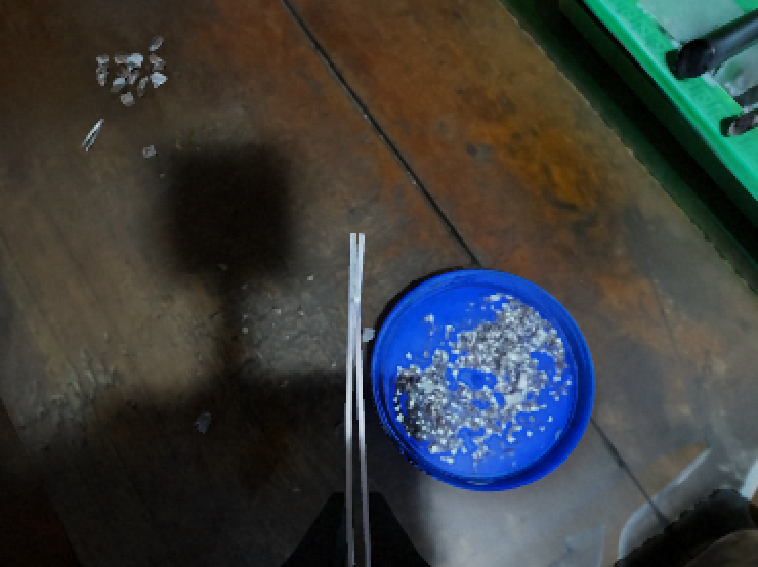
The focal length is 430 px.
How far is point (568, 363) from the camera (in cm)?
17.1
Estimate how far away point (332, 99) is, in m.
0.196
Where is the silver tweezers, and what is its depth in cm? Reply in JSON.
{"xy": [353, 301], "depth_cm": 11.4}
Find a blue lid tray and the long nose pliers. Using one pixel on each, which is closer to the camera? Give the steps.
Blue lid tray: pixel (461, 291), depth ≈ 17.7 cm
Long nose pliers: pixel (738, 35), depth ≈ 14.5 cm
Comparison: 14.5 < 17.7
Closer: long nose pliers
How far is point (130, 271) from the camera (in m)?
0.183
